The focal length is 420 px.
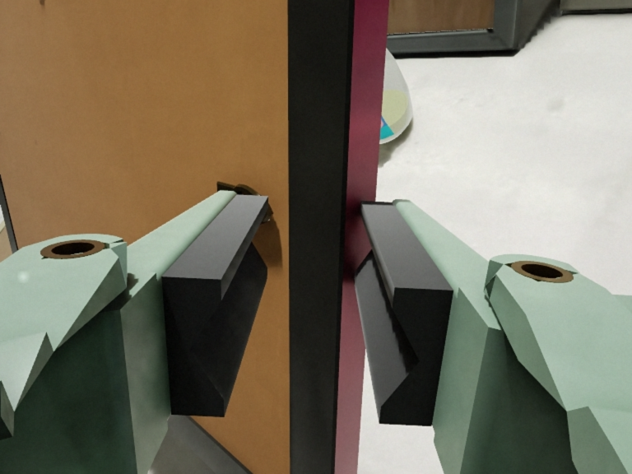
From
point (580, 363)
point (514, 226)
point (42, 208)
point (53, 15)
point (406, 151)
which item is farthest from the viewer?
point (406, 151)

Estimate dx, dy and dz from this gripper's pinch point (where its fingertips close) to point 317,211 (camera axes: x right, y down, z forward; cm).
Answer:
(0.1, -0.7, 0.0)

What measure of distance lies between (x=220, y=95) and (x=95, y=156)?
0.328 feet

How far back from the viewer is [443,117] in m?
0.394

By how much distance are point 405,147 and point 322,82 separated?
0.315 metres

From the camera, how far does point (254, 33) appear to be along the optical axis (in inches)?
4.07

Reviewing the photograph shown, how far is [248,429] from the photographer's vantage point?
0.154 m

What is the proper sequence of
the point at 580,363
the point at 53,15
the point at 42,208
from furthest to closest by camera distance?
the point at 42,208
the point at 53,15
the point at 580,363

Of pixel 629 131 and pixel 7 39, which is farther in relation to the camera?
pixel 629 131

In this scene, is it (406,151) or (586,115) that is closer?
(586,115)

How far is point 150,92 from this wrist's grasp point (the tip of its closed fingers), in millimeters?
86

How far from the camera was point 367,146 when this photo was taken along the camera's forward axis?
97mm

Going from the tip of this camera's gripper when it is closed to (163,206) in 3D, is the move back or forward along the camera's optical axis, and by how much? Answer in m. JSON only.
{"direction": "forward", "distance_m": 0.054}

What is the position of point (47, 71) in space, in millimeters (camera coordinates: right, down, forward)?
(-129, -80, 202)

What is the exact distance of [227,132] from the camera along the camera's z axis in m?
0.120

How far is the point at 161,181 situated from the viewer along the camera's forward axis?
0.153 metres

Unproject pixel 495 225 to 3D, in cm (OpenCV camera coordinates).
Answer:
(13.0, -0.9, 30.4)

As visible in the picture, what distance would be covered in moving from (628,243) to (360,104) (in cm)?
24.9

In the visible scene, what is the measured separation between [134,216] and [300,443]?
11.1cm

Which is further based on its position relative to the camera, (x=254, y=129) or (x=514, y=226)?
(x=514, y=226)

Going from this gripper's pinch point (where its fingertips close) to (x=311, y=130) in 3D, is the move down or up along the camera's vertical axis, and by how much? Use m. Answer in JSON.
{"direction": "up", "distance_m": 0.026}

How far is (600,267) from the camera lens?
0.257m

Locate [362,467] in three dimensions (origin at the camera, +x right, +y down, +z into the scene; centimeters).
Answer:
(2.7, 13.5, 24.6)

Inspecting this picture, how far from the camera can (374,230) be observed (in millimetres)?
77

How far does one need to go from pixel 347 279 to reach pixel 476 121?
32.1 cm

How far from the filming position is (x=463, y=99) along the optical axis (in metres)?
0.396

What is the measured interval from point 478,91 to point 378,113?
13.59 inches
